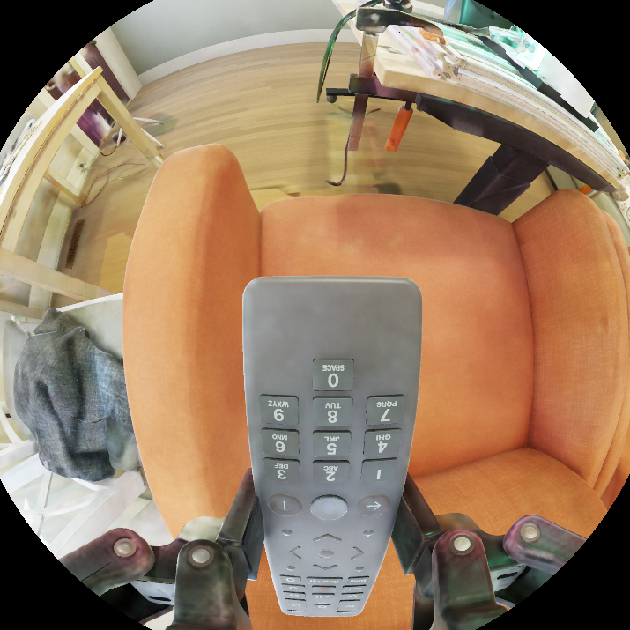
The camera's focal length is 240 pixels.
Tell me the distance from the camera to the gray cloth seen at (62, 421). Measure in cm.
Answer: about 24.7 cm
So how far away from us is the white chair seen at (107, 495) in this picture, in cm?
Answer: about 23.7 cm
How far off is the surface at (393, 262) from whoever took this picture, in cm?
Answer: about 38.2 cm
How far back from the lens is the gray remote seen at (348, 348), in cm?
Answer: about 5.7 cm
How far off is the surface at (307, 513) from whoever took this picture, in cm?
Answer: about 5.7 cm
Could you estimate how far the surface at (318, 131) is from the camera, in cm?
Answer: about 105.3 cm
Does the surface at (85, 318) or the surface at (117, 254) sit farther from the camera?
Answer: the surface at (117, 254)
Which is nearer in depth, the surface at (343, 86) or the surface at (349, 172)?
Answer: the surface at (349, 172)
